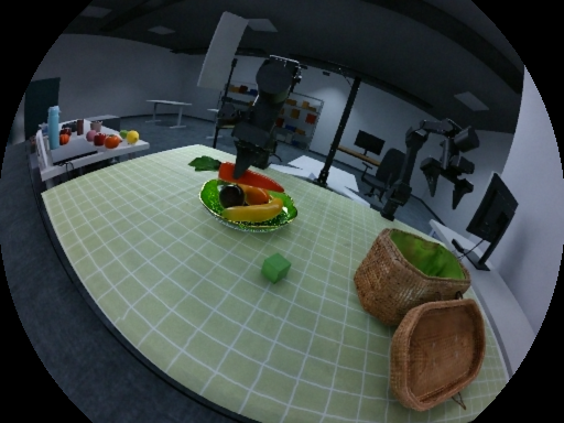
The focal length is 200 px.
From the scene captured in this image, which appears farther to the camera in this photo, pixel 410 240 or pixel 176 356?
pixel 410 240

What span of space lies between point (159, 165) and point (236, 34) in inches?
31.89

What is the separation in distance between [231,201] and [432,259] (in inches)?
20.27

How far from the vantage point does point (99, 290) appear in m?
0.180

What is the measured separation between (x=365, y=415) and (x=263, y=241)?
369 millimetres

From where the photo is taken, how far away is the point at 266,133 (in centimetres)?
28.7

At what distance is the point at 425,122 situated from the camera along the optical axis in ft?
1.822

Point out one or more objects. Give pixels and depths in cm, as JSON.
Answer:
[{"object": "dark purple mangosteen", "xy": [227, 199], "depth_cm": 42.6}, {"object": "screen", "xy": [490, 206], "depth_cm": 53.7}, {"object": "red carrot", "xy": [223, 174], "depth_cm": 36.8}, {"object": "laptop", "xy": [75, 145], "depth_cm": 52.9}, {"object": "green block", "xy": [273, 269], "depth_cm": 30.6}, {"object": "yellow banana", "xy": [266, 215], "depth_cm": 44.9}]

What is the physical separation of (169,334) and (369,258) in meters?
0.353

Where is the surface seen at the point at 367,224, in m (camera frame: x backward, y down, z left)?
(-0.646, 0.045, -0.302)

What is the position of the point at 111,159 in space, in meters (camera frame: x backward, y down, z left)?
(-0.881, -0.334, 1.086)

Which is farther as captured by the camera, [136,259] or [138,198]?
[138,198]

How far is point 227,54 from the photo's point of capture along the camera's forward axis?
2.552 feet

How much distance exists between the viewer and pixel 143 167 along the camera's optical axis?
538 mm

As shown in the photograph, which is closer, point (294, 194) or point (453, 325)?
point (453, 325)

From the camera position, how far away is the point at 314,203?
66.5cm

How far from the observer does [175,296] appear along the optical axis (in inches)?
9.19

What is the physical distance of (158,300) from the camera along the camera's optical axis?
0.216 metres
